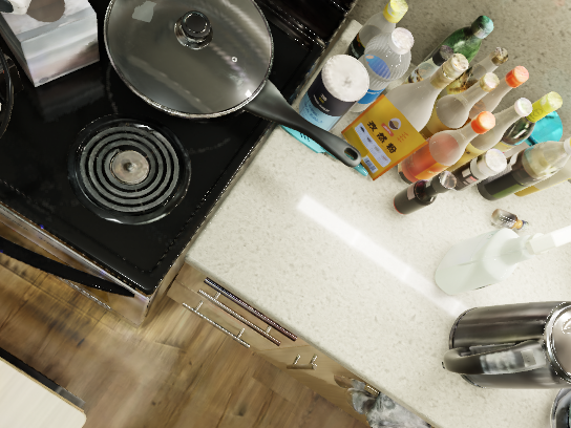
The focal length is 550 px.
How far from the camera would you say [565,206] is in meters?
1.164

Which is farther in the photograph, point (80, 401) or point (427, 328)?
point (80, 401)

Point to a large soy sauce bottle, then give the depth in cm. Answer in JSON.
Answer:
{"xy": [529, 164], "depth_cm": 96.4}

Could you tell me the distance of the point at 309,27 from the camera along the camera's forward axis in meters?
1.016

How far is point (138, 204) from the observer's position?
892 mm

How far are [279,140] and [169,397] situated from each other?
3.247 feet

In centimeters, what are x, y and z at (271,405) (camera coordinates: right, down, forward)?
(-4.5, 60.6, 171.5)

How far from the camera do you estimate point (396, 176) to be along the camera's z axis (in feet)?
3.495

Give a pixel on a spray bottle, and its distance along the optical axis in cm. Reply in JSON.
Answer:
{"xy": [483, 262], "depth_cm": 89.3}

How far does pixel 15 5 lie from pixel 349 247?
0.652m

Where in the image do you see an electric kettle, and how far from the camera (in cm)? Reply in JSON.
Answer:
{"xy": [563, 345], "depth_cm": 78.3}

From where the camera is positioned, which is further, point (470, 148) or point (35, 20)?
point (470, 148)

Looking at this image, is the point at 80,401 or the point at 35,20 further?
the point at 80,401

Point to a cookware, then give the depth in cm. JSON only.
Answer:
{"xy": [193, 34], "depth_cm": 83.0}

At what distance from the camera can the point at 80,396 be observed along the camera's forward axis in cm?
157.8

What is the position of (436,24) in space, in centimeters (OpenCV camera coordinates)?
(28.6, -35.9, 103.2)

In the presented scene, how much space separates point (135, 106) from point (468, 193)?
66.3 cm

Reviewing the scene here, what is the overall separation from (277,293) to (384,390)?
258mm

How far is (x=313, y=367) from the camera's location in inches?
45.03

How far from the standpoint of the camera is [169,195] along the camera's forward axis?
89.0 cm

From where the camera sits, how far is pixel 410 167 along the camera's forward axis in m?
1.019
